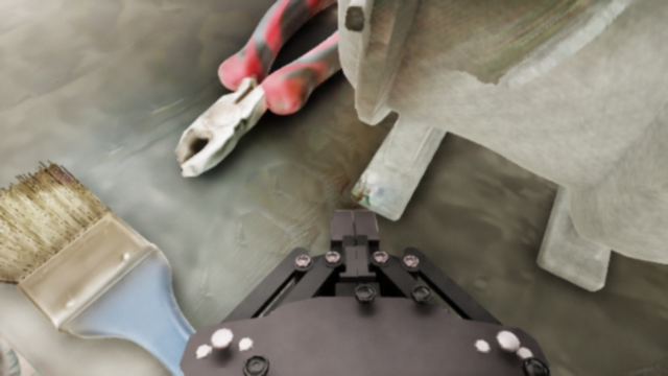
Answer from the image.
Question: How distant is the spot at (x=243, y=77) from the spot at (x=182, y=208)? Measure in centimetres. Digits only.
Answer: 8.0

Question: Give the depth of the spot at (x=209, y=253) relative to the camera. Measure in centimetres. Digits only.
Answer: 16.9

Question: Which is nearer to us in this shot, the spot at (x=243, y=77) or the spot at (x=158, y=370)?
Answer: spot at (x=158, y=370)

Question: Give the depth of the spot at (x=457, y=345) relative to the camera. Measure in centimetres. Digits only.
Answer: 9.4

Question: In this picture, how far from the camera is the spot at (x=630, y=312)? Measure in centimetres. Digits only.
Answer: 15.5

